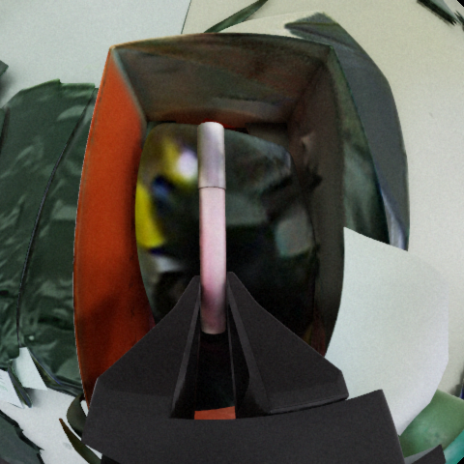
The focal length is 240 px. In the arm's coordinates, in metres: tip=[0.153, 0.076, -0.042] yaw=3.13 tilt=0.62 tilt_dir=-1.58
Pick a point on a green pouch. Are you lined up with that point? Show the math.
Green pouch: pixel (25, 126)
Going straight down, the gripper lands at: (213, 277)
Error right in the picture ≈ -0.215 m
Error up in the picture ≈ 0.159 m
Picture right, in the arm's axes = (cos(yaw), sin(yaw)) = (cos(3.13), sin(3.13)) = (-1.000, 0.012)
Picture up, in the arm's axes = (-sin(yaw), cos(yaw)) = (-0.012, -1.000)
Move = error right × picture right + error up × picture up = -0.215 × (-1.000, 0.012) + 0.159 × (-0.012, -1.000) = (0.213, -0.162) m
New position = tip + move = (0.153, 0.076) + (0.213, -0.162) = (0.366, -0.086) m
Distance to move = √(0.213² + (-0.162)²) = 0.268 m
Lined up (within 0.02 m)? 0.268 ≥ 0.02, so no
